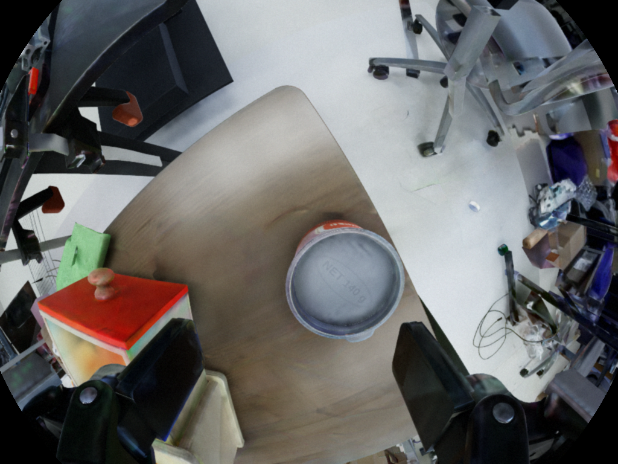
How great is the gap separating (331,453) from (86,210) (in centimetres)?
150.2

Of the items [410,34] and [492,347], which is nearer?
[410,34]

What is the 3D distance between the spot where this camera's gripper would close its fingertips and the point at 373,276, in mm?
69

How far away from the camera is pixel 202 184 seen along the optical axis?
0.549 ft

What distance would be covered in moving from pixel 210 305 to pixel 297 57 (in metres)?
0.98

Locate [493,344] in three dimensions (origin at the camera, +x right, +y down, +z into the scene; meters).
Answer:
(1.119, 0.683, 0.987)

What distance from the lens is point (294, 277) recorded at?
0.427 ft

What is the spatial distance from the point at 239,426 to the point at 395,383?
197mm

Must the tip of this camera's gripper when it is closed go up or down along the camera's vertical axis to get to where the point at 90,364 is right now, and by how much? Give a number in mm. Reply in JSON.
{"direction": "down", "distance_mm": 89}

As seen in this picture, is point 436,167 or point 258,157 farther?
point 436,167

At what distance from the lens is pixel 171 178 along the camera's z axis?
166mm

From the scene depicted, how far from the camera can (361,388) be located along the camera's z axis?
0.657 feet

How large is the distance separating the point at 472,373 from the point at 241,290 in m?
1.60

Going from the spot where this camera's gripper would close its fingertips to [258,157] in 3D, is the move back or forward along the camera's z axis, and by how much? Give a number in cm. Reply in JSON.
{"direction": "forward", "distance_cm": 8.7}

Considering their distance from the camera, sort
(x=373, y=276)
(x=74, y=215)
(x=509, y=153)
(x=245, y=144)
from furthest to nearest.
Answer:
(x=74, y=215)
(x=509, y=153)
(x=245, y=144)
(x=373, y=276)

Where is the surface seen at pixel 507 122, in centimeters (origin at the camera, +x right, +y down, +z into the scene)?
(100.4, -55.2, 78.7)

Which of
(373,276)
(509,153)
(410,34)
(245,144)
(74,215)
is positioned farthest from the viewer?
(74,215)

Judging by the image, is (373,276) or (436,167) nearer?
(373,276)

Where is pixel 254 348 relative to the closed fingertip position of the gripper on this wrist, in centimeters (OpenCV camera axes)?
(-4.5, 6.9, 11.4)

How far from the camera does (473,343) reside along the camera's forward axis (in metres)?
0.97

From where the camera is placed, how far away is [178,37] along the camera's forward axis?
60.3 centimetres

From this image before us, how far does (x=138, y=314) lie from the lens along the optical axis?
0.377 ft

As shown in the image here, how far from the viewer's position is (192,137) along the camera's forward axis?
0.83m

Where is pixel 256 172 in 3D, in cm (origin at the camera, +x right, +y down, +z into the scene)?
(-3.9, -4.4, 16.6)

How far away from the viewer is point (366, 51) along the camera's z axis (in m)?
0.76

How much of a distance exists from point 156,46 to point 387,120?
929 millimetres

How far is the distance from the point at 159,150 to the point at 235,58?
61.4cm
